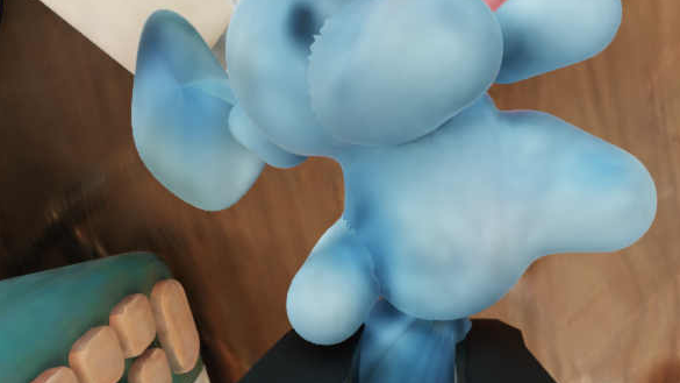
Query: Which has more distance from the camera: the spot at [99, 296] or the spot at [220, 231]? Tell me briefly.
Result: I think the spot at [220, 231].
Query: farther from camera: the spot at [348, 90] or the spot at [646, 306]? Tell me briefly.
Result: The spot at [646, 306] is the more distant one.
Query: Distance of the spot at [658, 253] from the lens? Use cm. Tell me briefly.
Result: 22.6 cm or so.
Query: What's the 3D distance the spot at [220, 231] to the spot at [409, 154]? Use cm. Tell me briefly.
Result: Roughly 17.9 cm in a straight line.
